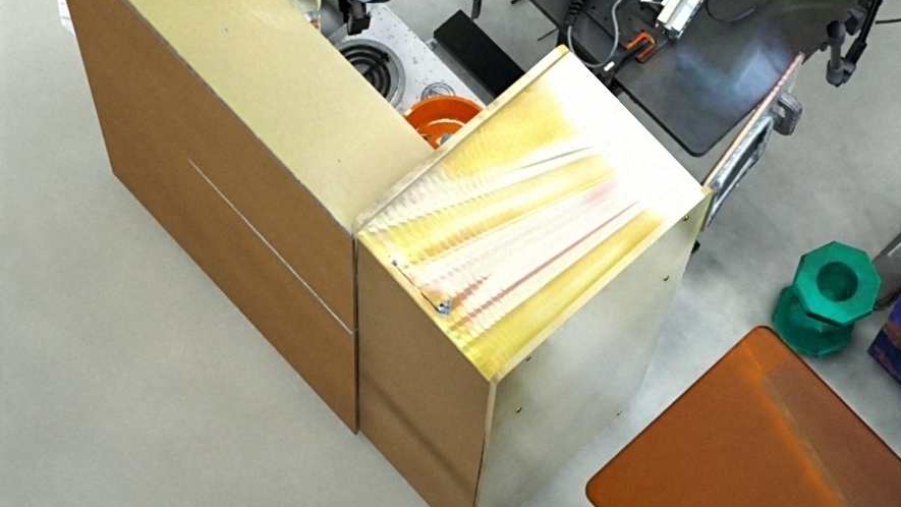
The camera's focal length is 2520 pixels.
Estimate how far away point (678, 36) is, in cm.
366.4
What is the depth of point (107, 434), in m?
4.129
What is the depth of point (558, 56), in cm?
332.3
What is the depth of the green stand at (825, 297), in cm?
403.8
